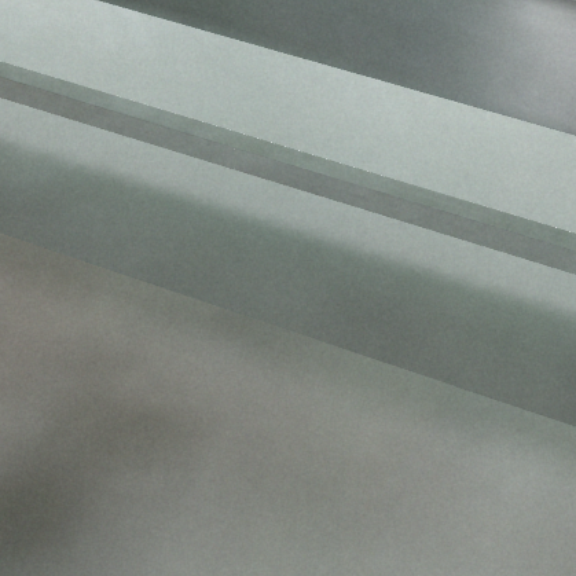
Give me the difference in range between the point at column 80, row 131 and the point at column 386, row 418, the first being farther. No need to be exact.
66 cm
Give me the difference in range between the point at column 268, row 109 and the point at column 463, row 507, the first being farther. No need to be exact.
83 cm
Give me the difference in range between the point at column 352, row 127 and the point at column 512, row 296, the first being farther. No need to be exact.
45 cm
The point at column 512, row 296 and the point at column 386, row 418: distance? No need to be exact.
37 cm
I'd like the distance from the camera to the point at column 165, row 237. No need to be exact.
132 cm
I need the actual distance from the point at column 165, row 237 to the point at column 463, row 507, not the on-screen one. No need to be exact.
79 cm
